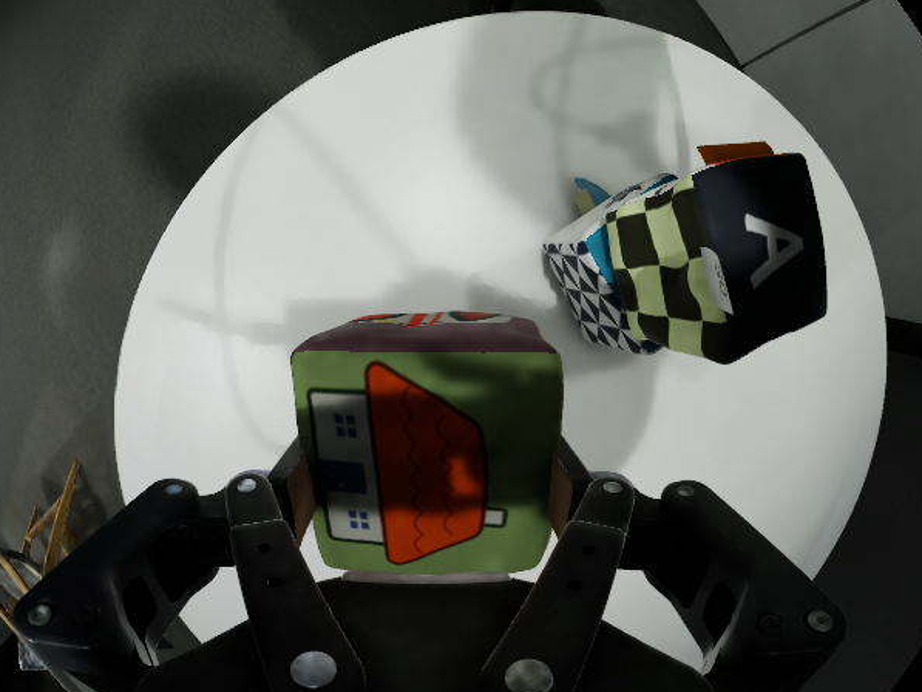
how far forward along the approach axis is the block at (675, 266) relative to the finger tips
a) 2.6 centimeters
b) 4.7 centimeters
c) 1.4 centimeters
c
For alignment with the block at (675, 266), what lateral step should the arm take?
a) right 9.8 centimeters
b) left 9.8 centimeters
a
